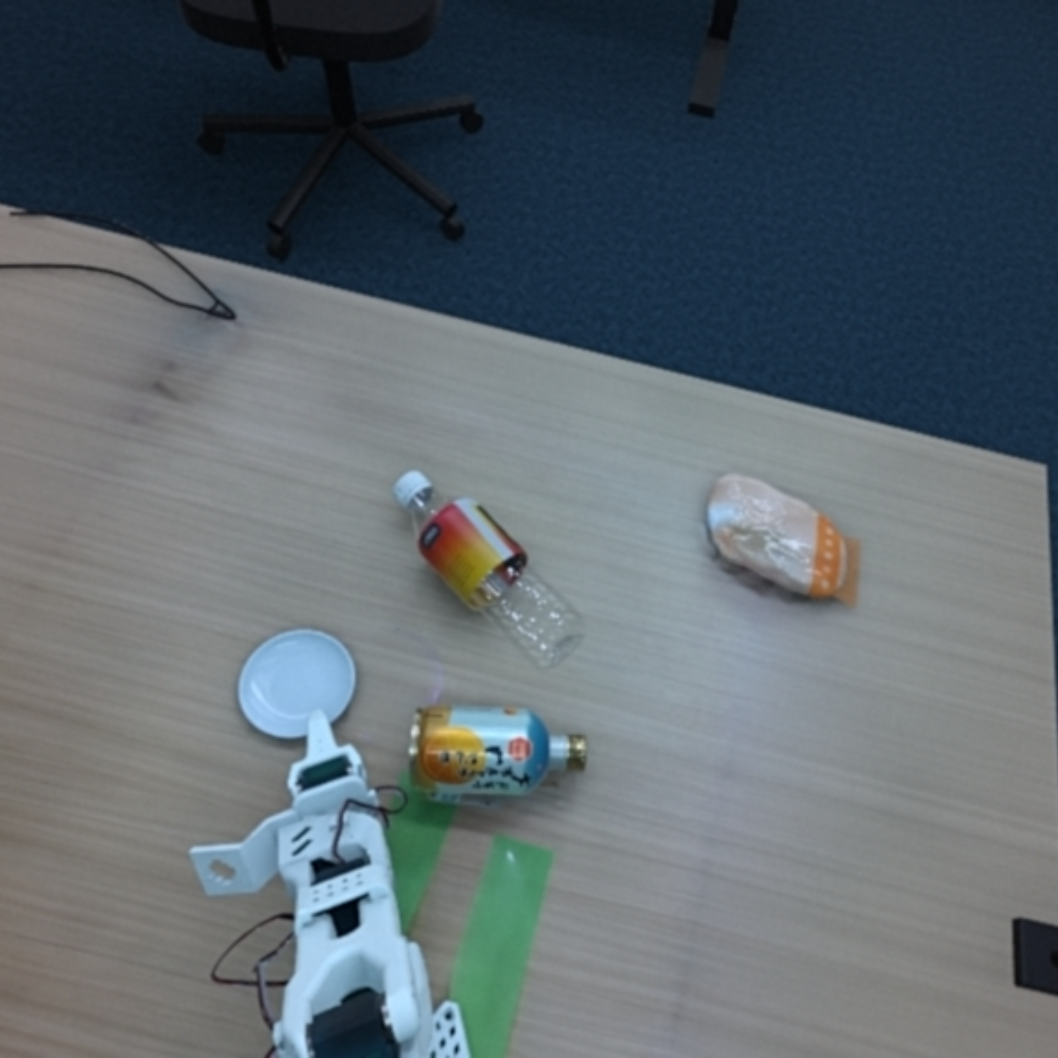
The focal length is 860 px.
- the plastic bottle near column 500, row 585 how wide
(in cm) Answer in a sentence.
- The width of the plastic bottle near column 500, row 585 is 6.6 cm.
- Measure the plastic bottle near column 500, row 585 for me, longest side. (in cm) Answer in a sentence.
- End to end, the plastic bottle near column 500, row 585 spans about 19.6 cm.
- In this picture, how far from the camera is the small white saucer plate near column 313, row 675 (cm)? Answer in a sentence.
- Looking through the camera, the small white saucer plate near column 313, row 675 is about 71.1 cm away.
